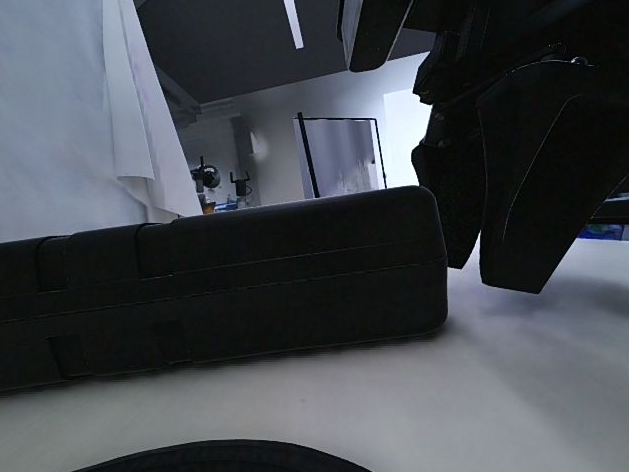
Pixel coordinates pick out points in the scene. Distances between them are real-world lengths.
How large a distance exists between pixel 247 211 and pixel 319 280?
1.42 inches

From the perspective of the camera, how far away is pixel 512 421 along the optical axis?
0.051m

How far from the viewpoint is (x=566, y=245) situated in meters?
0.089

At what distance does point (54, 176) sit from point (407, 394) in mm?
639

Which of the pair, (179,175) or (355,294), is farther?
(179,175)

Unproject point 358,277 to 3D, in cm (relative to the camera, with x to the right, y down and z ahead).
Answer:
(1.5, 1.5, 8.4)

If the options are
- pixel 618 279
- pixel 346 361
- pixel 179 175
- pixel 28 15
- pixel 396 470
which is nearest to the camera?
pixel 396 470

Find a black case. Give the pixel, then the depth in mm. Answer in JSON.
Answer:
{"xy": [322, 296], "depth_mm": 85}

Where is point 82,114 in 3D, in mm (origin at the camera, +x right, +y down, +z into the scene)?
(-475, -248, 497)

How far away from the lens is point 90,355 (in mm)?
88

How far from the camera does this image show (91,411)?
0.246ft

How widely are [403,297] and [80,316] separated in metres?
0.115

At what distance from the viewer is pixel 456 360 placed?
7.4 centimetres

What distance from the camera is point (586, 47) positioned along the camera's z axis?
0.241 ft

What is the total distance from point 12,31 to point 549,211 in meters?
0.739

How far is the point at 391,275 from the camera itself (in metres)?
0.084

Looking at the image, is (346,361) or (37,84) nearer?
(346,361)

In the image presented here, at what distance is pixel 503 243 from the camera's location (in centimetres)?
9.0
